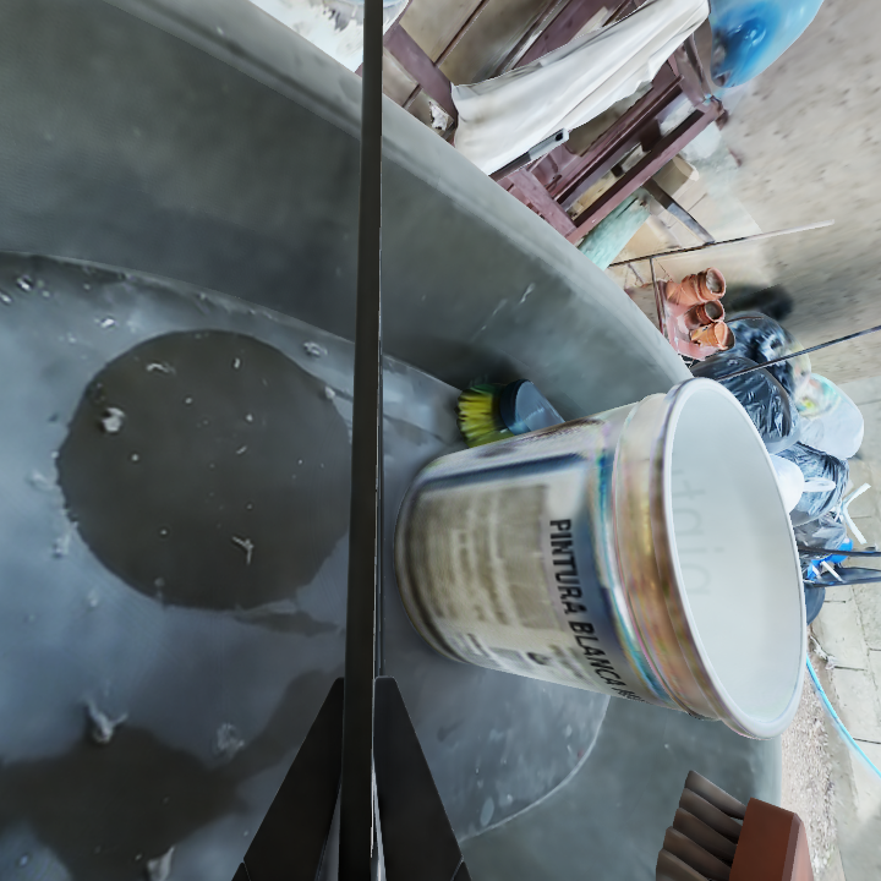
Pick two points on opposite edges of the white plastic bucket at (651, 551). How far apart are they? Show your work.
Real size ≈ 23.7 cm
Opposite edges: (436, 651), (795, 538)
Apparent size = √((795 − 436)² + (651 − 538)²) = 376 px
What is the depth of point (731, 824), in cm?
20.4
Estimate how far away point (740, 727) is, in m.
0.209
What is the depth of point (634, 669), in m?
0.229
